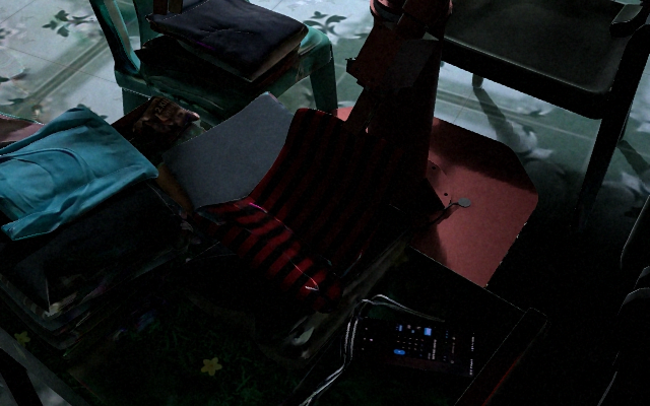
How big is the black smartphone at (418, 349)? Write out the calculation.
Actual span ~ 16.8 cm
Opposite edges: (356, 339), (478, 359)
Span in the image = sqrt((478 - 356)**2 + (359 - 339)**2) = 124 px
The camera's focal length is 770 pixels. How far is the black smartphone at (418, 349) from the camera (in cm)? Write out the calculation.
Distance = focal length * actual span / span in the image = 770 * 16.8 / 124 = 104.3 cm
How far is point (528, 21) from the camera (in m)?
1.83
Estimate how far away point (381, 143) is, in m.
1.04
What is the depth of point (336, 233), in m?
1.08
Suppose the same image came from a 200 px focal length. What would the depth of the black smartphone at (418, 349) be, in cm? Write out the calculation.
Distance = focal length * actual span / span in the image = 200 * 16.8 / 124 = 27.1 cm
